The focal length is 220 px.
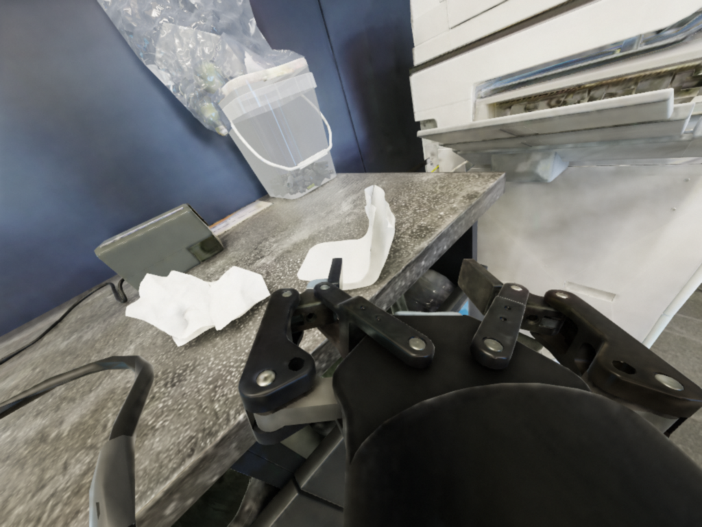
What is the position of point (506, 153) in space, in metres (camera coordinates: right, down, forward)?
(0.345, -0.245, 0.499)

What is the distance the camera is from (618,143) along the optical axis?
0.366 meters

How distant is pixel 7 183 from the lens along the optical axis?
0.432 meters

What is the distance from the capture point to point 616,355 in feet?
0.254

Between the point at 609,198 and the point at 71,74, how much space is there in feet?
3.797

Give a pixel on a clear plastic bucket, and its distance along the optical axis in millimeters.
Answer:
(293, 114), 488 millimeters

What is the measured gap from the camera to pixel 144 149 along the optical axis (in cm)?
53.2

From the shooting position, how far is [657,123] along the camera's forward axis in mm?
275

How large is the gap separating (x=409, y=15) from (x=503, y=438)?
130.2 cm

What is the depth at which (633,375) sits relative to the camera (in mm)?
71

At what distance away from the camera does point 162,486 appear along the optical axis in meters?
0.149

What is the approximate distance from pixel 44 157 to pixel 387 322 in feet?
2.496

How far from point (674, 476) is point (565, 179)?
740 millimetres

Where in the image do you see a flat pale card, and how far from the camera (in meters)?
(227, 224), 0.593 meters

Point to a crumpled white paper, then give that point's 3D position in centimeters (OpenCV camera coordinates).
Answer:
(161, 307), at (-20.3, 4.7, 24.1)

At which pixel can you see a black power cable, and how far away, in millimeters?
[117, 298], 416 millimeters

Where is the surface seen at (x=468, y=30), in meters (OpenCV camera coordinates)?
(0.270, -0.534, 0.515)

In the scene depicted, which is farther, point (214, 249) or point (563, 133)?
point (214, 249)

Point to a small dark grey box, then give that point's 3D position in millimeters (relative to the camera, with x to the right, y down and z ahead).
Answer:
[149,249], at (-348, -24, 387)

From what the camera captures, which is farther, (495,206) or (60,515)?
(495,206)

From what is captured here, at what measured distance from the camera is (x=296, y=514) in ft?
0.901

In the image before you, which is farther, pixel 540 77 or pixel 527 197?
pixel 527 197
